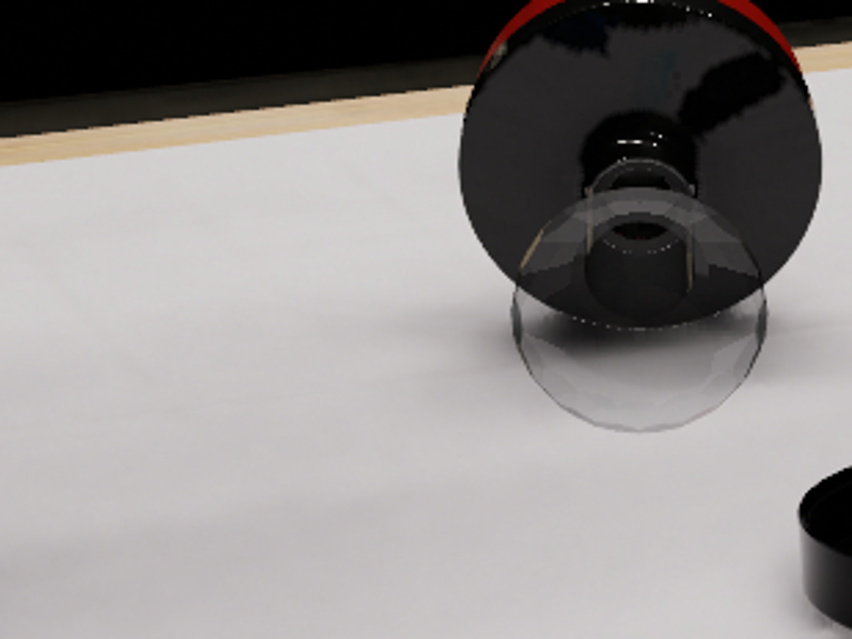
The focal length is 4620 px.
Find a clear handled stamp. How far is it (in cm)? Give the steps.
Location: (585, 111)
Opposite edges: (460, 126), (790, 257)
Size in pixels = sqrt((790 - 460)^2 + (257 - 126)^2) = 355 px
Physical size ≈ 5.1 cm
Distance from the camera = focal length * physical size / size in pixels = 4620 * 5.1 / 355 = 66.4 cm
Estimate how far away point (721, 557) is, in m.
0.575
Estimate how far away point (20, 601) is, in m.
0.569
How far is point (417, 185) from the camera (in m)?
0.756
